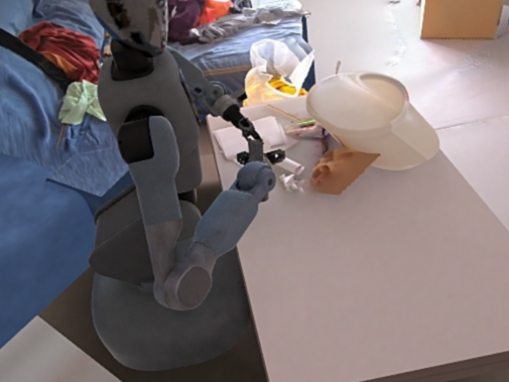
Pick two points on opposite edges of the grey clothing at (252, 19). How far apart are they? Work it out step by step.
Actual span ≈ 63.2 cm
Edges: (191, 35), (296, 8)
Span in pixels = √((296 - 191)² + (35 - 8)²) = 108 px
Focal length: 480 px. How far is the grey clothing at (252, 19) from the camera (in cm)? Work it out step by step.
Distance = focal length · actual span / span in pixels = 480 · 63.2 / 108 = 280.9 cm
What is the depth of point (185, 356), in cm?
160.1
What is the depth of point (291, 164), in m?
1.720
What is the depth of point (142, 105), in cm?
113.3
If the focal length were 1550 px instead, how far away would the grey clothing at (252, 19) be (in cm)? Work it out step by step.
Distance = focal length · actual span / span in pixels = 1550 · 63.2 / 108 = 907.0 cm
